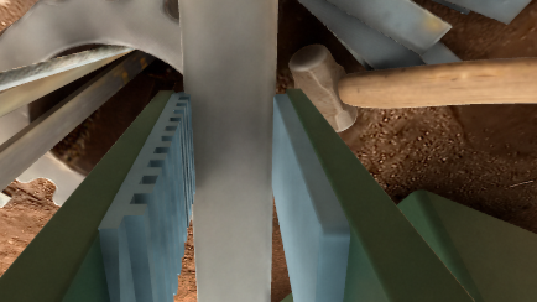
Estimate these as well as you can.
Q1. Quick sanity check: is the hammer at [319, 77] closer than 50 cm to the end effector tips?
A. No
B. Yes
A1. B.

